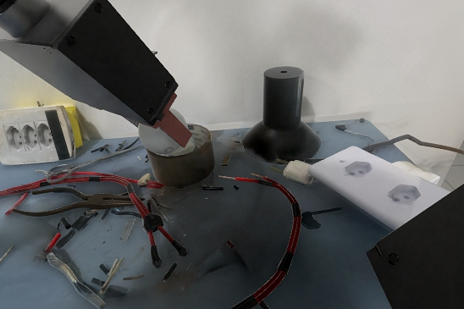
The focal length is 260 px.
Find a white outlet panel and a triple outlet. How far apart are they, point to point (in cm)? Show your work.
White outlet panel: pixel (385, 194), depth ~ 24.2 cm
Triple outlet: pixel (32, 144), depth ~ 40.0 cm
Gap across the image ~ 45.3 cm
Depth gap = 40.0 - 24.2 = 15.8 cm
Distance = sqrt(gap across the image**2 + depth gap**2) = sqrt(45.3**2 + 15.8**2) = 48.0 cm
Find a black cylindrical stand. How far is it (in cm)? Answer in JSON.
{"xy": [269, 140], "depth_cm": 35.1}
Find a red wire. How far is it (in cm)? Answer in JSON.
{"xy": [274, 280], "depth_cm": 20.6}
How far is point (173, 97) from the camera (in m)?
0.233
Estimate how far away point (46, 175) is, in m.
0.367
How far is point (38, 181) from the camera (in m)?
0.352
